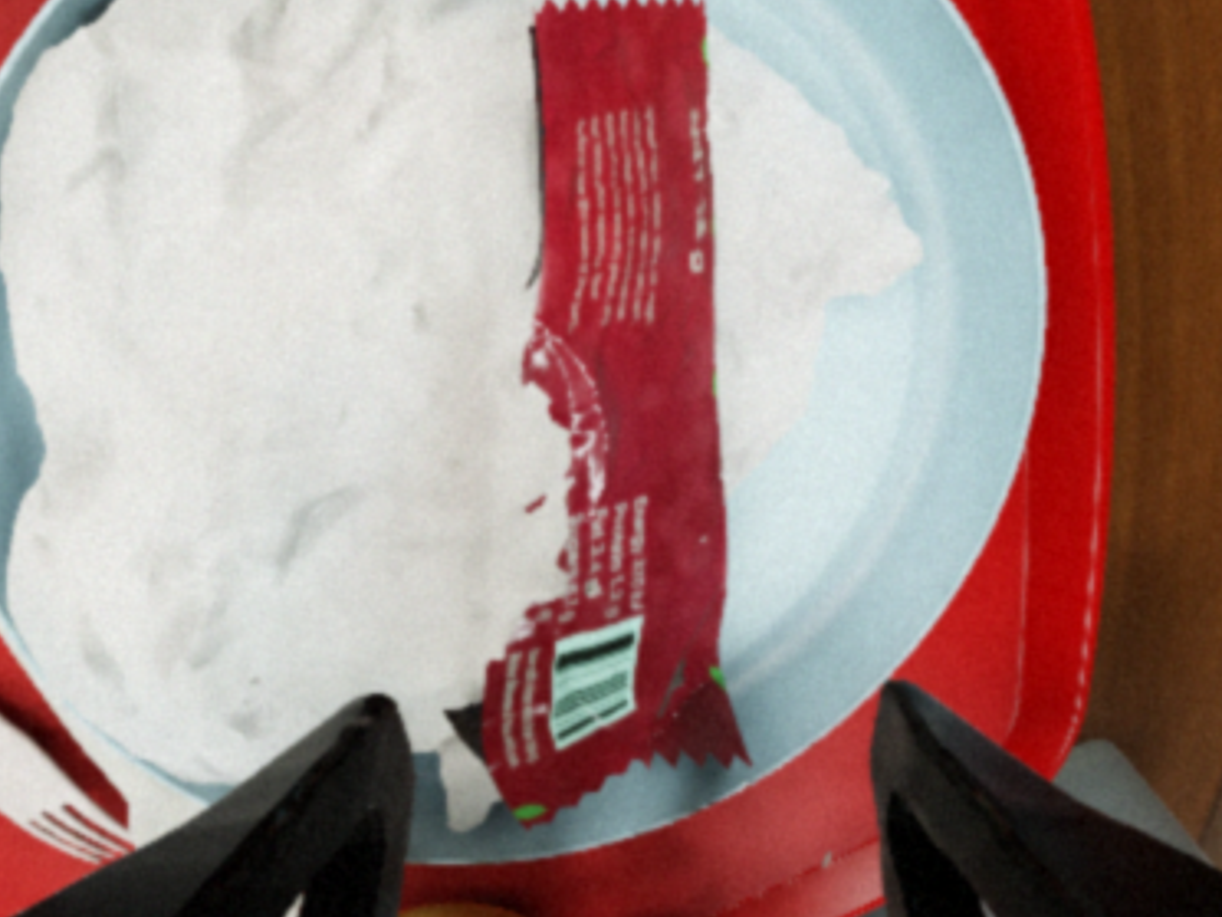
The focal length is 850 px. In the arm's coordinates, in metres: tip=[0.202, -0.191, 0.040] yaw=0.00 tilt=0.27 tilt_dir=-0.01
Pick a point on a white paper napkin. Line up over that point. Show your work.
White paper napkin: pixel (264, 172)
Where the gripper would land: (555, 542)
Gap right in the image ≈ -0.034 m
Gap up in the image ≈ 0.064 m
Image right, in the arm's axes = (cos(yaw), sin(yaw)) = (cos(0.00), sin(0.00)) = (1.000, 0.000)
Image up, in the arm's axes = (-sin(yaw), cos(yaw)) = (0.000, 1.000)
Move = gap right × image right + gap up × image up = -0.034 × (1.000, 0.000) + 0.064 × (0.000, 1.000) = (-0.034, 0.064) m
Target = tip + move = (0.202, -0.191) + (-0.034, 0.064) = (0.168, -0.127) m
Distance to move = √((-0.034)² + 0.064²) = 0.072 m
Lined up before moving (within 0.02 m)? 0.072 ≥ 0.02, so no
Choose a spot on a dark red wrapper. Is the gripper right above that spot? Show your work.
Dark red wrapper: pixel (592, 67)
Where the gripper would land: (555, 542)
Gap right in the image ≈ 0.007 m
Gap up in the image ≈ 0.072 m
Image right, in the arm's axes = (cos(yaw), sin(yaw)) = (cos(0.00), sin(0.00)) = (1.000, 0.000)
Image up, in the arm's axes = (-sin(yaw), cos(yaw)) = (0.000, 1.000)
Move = gap right × image right + gap up × image up = 0.007 × (1.000, 0.000) + 0.072 × (0.000, 1.000) = (0.007, 0.072) m
Target = tip + move = (0.202, -0.191) + (0.007, 0.072) = (0.209, -0.119) m
Distance to move = √(0.007² + 0.072²) = 0.072 m
Lined up (within 0.02 m)? 0.072 ≥ 0.02, so no
